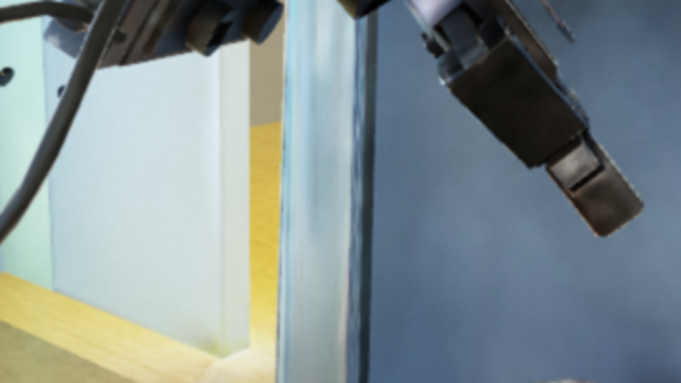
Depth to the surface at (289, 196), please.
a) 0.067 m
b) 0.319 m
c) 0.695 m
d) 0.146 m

c)

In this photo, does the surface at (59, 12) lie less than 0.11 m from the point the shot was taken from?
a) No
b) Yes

a)

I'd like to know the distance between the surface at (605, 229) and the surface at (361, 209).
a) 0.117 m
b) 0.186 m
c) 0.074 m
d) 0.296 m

d)

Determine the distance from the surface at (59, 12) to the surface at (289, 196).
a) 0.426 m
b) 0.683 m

a)

